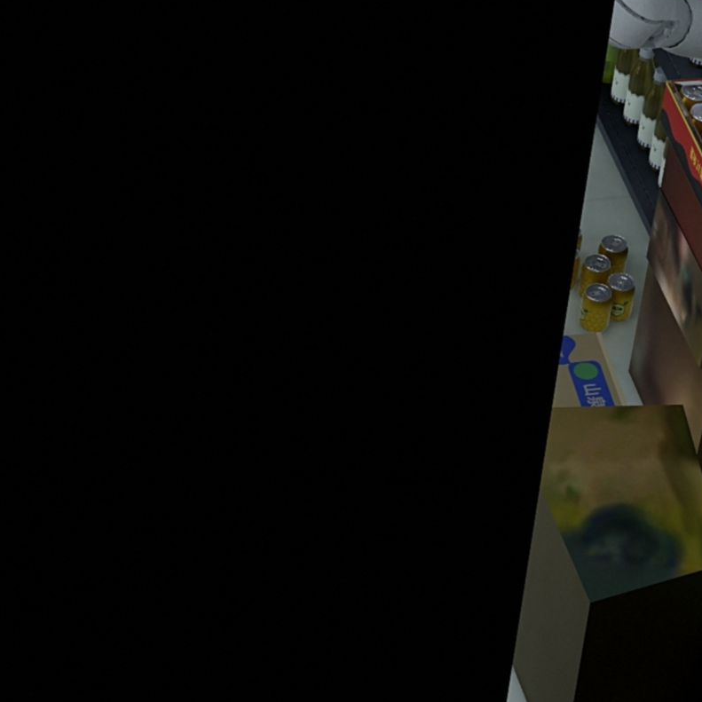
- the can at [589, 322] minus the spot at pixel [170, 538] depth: 2.15 m
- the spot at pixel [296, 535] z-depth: 3.06 m
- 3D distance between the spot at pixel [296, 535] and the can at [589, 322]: 2.20 m
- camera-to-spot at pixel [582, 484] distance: 4.14 m
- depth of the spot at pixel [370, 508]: 3.05 m
